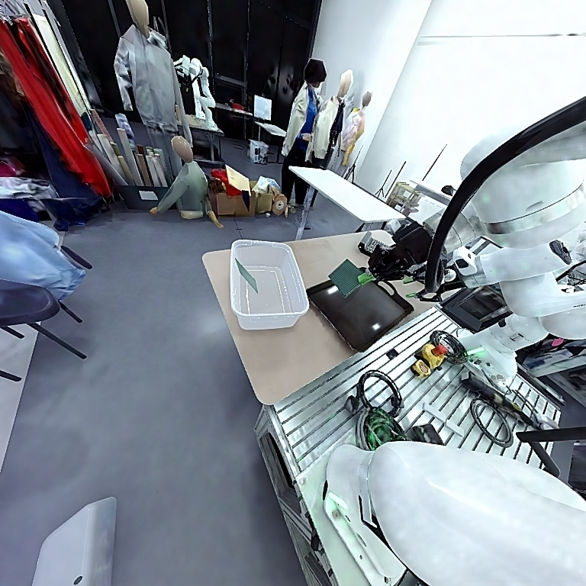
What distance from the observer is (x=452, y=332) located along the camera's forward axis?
93.1 cm

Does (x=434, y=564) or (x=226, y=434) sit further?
(x=226, y=434)

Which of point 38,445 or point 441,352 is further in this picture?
point 38,445

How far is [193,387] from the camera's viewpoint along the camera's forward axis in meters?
1.16

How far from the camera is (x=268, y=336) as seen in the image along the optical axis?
1.773 feet

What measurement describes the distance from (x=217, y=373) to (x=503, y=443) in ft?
4.54

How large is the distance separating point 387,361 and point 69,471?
1537 millimetres

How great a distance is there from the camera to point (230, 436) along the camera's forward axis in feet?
3.43

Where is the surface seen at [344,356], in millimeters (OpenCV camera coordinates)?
(158, 196, 553)

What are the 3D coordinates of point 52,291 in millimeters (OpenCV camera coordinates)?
(-1384, -11, 1035)

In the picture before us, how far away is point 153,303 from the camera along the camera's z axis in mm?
1484

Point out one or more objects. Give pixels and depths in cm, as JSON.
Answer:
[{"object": "green pcb", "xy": [349, 273], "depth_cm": 52.6}, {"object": "clear plastic box", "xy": [284, 278], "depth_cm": 71.3}, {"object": "emergency stop button", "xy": [426, 353], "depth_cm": 72.3}]

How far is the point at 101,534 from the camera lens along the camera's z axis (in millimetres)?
684

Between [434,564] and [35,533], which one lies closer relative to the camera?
[434,564]

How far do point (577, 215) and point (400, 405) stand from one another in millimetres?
598

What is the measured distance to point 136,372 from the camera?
1.15 metres

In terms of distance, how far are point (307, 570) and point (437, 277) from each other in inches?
47.91

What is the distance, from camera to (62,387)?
1.02m
